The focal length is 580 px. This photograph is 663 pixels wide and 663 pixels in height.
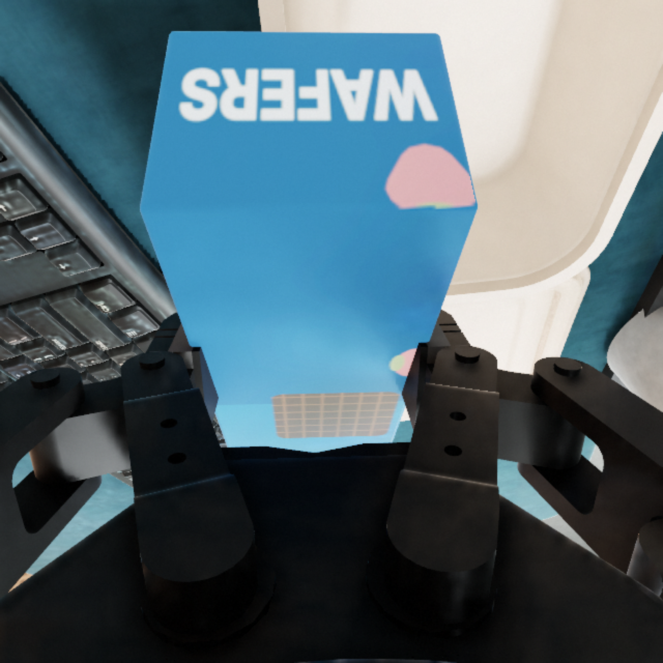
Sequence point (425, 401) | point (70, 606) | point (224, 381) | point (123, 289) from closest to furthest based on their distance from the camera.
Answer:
point (70, 606), point (425, 401), point (224, 381), point (123, 289)

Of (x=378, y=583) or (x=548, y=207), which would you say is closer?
(x=378, y=583)

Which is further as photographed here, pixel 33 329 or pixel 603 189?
pixel 33 329

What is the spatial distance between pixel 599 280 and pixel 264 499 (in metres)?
0.315

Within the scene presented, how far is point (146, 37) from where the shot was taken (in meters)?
0.204

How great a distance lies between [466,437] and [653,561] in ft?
0.096

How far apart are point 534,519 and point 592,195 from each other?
18.4cm

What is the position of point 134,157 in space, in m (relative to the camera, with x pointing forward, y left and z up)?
(0.244, 0.084, 0.074)

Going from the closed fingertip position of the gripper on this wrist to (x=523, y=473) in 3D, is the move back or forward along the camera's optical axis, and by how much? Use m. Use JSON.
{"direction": "back", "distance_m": 0.037}

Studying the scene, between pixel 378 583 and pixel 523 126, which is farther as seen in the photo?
pixel 523 126

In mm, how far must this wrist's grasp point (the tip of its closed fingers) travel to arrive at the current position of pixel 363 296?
49

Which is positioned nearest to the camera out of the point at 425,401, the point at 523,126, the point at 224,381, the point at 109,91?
the point at 425,401

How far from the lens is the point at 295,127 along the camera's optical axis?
96mm

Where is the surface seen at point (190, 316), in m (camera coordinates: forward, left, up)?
(0.112, 0.028, 0.003)

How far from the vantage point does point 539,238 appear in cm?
25.4

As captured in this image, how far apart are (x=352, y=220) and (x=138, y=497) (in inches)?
1.98

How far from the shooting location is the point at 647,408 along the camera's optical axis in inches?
3.91

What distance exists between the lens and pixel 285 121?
0.318 feet

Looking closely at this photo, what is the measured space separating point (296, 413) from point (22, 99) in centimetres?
16.6

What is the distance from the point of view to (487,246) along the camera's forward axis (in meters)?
0.261

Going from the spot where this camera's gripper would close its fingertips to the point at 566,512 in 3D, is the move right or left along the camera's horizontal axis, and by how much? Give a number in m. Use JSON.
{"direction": "right", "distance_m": 0.050}

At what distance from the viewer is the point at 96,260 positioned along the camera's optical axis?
0.269 metres

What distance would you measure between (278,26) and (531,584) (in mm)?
144

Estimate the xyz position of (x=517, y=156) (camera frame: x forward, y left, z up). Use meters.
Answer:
(0.257, -0.083, 0.078)

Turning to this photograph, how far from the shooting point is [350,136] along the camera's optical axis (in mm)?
96

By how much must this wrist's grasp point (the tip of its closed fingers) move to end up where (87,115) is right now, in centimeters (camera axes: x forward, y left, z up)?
(7.0, 9.0, 8.5)

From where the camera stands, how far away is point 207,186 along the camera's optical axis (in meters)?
0.089
